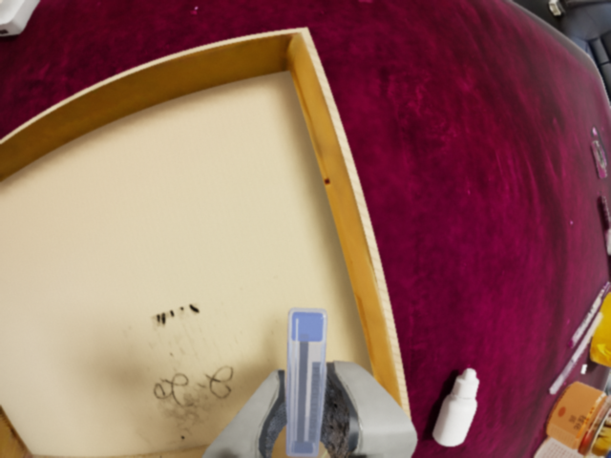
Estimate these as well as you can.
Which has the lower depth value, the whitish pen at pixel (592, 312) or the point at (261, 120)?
point at (261, 120)
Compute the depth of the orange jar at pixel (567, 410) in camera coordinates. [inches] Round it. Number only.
7
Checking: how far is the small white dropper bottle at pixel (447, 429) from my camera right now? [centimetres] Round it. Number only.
15
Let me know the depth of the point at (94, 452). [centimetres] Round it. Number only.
12
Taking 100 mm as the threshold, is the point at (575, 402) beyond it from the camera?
Yes
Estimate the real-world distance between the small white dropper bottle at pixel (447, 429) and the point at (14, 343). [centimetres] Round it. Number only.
31
